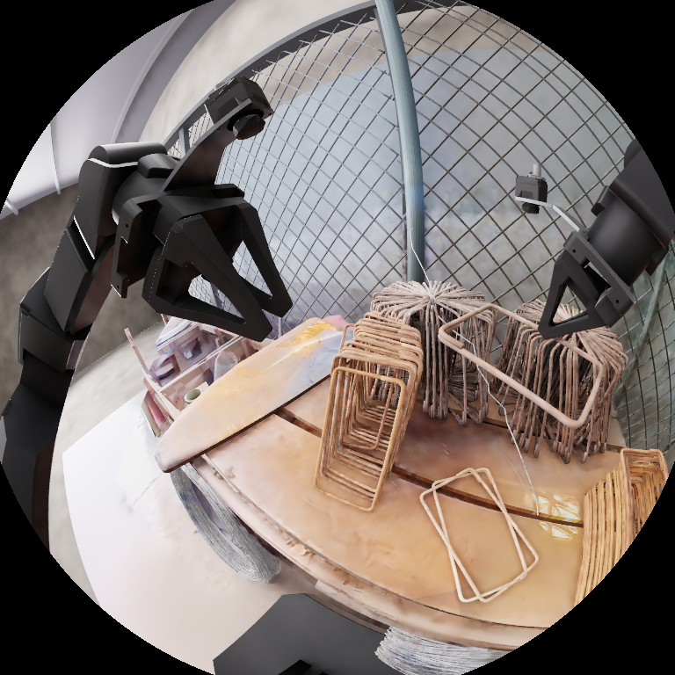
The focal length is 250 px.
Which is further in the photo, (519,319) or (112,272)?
(519,319)

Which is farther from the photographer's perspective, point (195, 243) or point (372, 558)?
point (372, 558)

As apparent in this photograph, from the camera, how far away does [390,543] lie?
0.243m

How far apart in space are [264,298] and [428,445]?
1.192 feet

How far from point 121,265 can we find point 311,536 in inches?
14.43

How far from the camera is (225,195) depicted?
0.149 m

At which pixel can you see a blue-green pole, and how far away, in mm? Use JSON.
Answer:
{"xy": [416, 210], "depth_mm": 525}

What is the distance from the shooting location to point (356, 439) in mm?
405

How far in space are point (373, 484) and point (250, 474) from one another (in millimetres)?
207

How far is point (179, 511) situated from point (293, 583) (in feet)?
2.799

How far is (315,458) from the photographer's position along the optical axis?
0.384 m

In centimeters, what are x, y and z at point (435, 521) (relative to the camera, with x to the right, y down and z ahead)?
(13.2, 24.8, 25.1)

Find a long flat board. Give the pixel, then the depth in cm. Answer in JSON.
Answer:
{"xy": [251, 404], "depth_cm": 48.8}

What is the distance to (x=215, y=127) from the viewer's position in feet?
0.269

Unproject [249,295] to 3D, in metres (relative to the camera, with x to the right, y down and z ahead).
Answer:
(-0.048, -0.023, 0.127)

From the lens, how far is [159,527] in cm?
93.7

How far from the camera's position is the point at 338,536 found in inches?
10.28

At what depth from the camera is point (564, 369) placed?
0.993 ft

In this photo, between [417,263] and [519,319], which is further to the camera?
[417,263]
